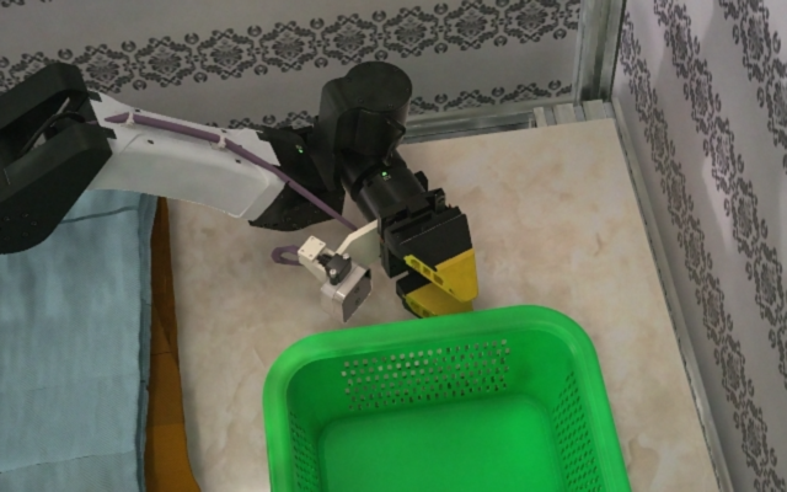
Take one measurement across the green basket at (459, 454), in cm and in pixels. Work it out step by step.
True size ≈ 27.1 cm
Edge pixels: (262, 398), (608, 398)
Size in the image = 608 − 262 = 346 px
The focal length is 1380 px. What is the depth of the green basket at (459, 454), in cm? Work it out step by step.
Depth = focal length × true size / size in the image = 1380 × 27.1 / 346 = 108.1 cm
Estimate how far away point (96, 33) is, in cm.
128.2
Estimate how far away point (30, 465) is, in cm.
105.1
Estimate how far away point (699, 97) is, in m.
1.110
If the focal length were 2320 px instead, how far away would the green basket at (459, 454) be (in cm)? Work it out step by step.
Depth = focal length × true size / size in the image = 2320 × 27.1 / 346 = 181.7 cm
